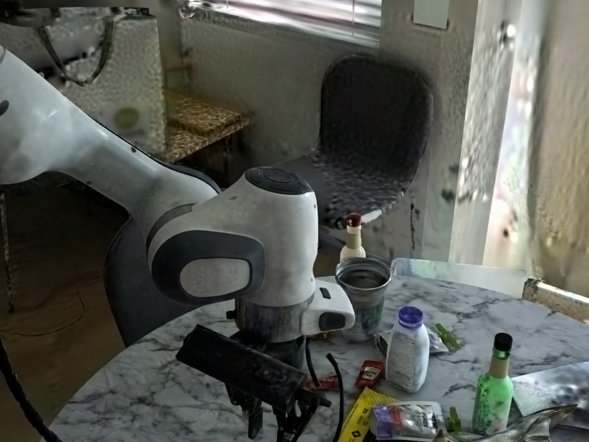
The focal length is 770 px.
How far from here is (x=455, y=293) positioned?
56.75 inches

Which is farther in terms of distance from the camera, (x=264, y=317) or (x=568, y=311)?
(x=568, y=311)

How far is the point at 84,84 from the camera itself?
7.722 feet

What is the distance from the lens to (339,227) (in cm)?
224.2

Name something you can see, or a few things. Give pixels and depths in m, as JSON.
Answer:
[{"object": "fruit pouch", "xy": [409, 414], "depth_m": 1.134}, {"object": "green bottle", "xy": [489, 394], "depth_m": 1.073}, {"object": "chair", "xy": [384, 117], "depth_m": 2.461}, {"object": "white bottle", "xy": [407, 373], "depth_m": 1.191}]

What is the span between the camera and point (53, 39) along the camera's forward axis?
229.1cm

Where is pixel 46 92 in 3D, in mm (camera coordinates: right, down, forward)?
(-215, -112, 671)

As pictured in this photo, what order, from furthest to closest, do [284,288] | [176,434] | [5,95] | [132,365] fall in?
[132,365]
[176,434]
[284,288]
[5,95]

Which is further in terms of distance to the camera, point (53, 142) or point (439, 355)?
point (439, 355)

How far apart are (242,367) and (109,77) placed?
5.999 feet

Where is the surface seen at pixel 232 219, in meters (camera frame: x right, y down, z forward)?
(-0.061, -0.001, 0.756)

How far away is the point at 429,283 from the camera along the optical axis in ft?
4.826

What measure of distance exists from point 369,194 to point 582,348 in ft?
3.803

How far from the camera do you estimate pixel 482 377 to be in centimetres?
109.0

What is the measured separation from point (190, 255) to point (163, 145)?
6.182 ft

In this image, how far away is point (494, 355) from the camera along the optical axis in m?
1.057

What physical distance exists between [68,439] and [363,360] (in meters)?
0.480

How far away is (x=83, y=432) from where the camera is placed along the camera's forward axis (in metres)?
1.144
